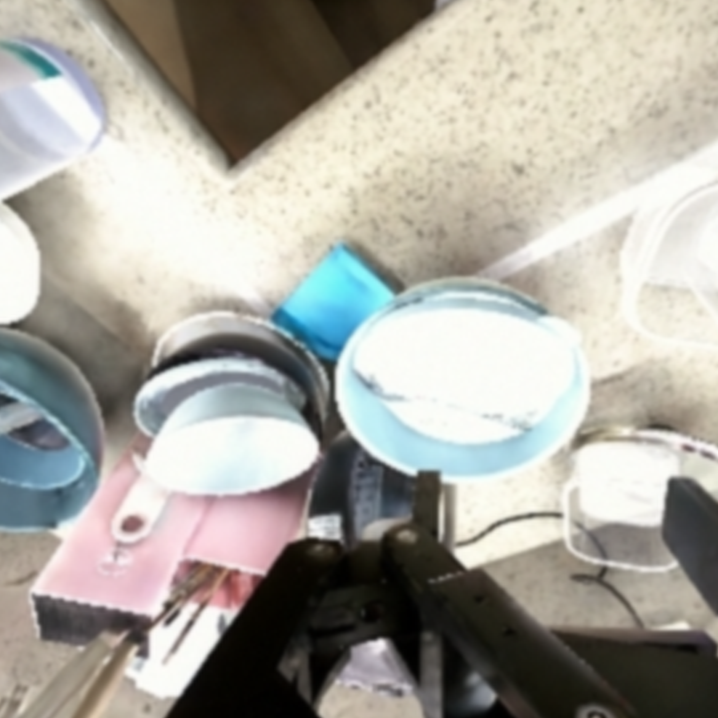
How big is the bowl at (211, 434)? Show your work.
Real span ≈ 14.1 cm
Opposite edges: (154, 438), (316, 438)
Span in the image = 316 − 154 = 162 px
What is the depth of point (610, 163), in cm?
41.2
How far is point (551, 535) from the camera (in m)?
0.727
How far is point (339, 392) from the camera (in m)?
0.446
